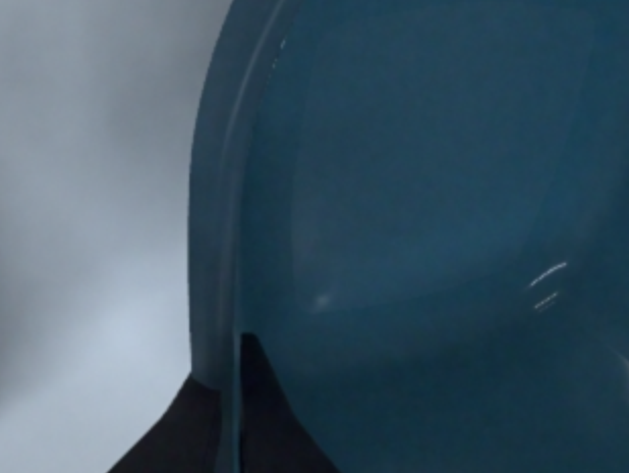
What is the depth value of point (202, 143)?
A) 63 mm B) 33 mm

A) 63 mm

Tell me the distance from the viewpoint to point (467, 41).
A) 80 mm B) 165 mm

B) 165 mm

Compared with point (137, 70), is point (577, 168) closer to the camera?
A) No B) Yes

A) No

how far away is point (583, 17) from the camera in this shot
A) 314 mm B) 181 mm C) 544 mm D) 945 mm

B) 181 mm

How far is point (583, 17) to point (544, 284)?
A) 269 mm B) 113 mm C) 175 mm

B) 113 mm

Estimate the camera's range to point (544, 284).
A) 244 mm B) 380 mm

A) 244 mm

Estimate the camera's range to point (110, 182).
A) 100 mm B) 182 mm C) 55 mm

B) 182 mm

